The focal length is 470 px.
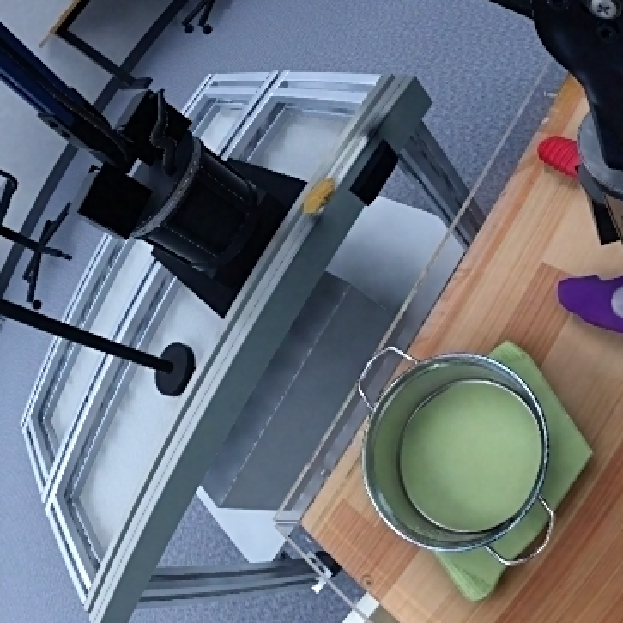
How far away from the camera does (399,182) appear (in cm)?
102.7

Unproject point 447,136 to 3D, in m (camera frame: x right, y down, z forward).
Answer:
(0.300, -0.404, 0.991)

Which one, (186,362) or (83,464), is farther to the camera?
(83,464)

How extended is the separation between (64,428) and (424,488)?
598 millimetres

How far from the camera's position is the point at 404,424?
25.0 cm

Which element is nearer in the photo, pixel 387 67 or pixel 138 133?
pixel 138 133

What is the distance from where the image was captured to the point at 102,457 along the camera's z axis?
1.753 feet

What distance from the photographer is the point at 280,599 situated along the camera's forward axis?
832mm

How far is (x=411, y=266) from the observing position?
0.70 metres

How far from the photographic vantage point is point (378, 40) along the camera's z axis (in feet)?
4.27

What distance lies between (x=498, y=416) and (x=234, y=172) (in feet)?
0.96

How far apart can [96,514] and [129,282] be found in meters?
0.31

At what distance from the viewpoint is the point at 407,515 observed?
0.22m

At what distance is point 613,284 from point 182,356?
0.39 meters

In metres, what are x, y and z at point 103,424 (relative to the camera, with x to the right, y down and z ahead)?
(-0.260, 0.135, 0.535)

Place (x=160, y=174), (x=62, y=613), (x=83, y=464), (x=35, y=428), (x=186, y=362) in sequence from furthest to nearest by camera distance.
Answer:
(x=62, y=613) → (x=35, y=428) → (x=83, y=464) → (x=186, y=362) → (x=160, y=174)

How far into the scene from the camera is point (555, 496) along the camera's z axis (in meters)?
0.19

